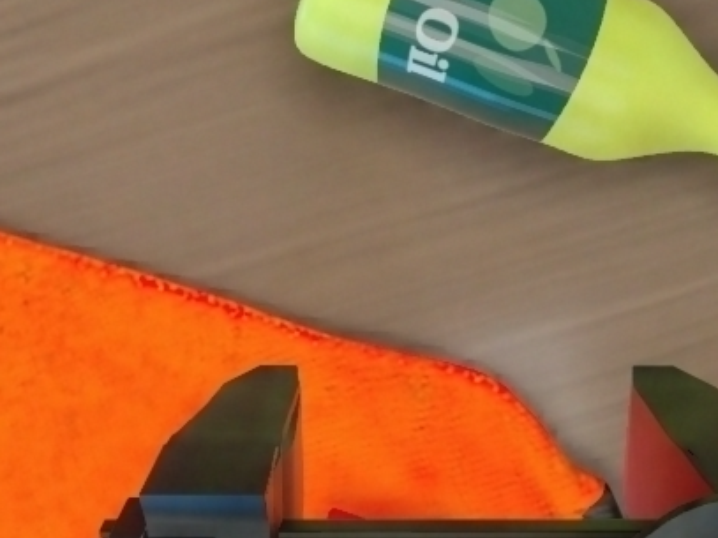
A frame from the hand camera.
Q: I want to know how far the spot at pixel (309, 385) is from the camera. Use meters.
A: roughly 0.234 m
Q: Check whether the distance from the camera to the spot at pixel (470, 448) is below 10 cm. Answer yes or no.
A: no
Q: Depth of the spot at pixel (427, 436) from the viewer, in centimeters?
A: roughly 23.7 cm
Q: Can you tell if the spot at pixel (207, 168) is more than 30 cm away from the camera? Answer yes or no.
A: no
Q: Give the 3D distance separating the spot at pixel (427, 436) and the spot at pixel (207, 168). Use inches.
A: roughly 3.0 in
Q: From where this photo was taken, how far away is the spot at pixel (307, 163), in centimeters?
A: roughly 22.9 cm
